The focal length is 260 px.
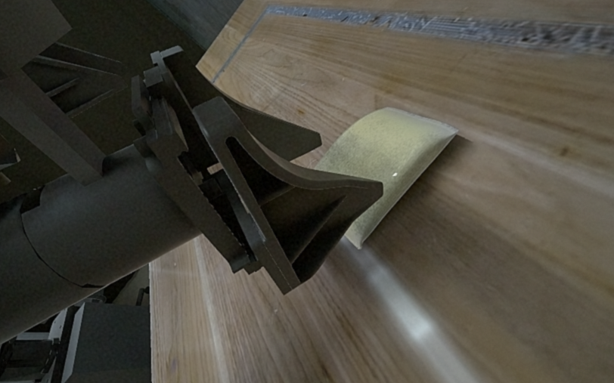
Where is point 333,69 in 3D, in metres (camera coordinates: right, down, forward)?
(0.031, -0.148, 0.307)

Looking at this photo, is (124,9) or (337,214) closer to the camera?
(337,214)

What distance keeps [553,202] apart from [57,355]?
2.364 feet

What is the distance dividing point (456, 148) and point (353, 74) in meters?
0.151

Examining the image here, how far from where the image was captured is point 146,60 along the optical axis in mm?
1612

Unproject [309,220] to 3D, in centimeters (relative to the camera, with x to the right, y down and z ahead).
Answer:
(0.1, 1.5, 13.4)

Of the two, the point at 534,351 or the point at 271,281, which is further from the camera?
the point at 271,281

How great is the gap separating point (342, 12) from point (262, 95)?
160 millimetres

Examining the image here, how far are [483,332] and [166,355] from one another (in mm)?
311

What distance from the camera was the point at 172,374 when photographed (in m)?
0.269

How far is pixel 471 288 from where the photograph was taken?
0.474 feet

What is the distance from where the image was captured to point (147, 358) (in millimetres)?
522

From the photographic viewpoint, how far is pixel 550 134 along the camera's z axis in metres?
0.150

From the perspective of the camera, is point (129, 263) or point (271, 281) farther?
point (271, 281)

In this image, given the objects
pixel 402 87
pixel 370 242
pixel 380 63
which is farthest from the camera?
pixel 380 63

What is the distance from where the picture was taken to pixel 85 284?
0.378 feet

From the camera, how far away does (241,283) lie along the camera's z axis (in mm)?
258

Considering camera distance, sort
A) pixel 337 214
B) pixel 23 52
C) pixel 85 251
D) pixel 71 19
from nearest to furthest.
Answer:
pixel 23 52 < pixel 85 251 < pixel 337 214 < pixel 71 19

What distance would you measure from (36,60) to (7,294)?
0.236 metres

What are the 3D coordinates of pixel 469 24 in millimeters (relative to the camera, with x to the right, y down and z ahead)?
(136, -140, 214)

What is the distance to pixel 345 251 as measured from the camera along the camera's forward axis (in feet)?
0.660

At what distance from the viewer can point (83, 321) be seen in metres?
0.493

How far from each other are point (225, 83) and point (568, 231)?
0.546 m
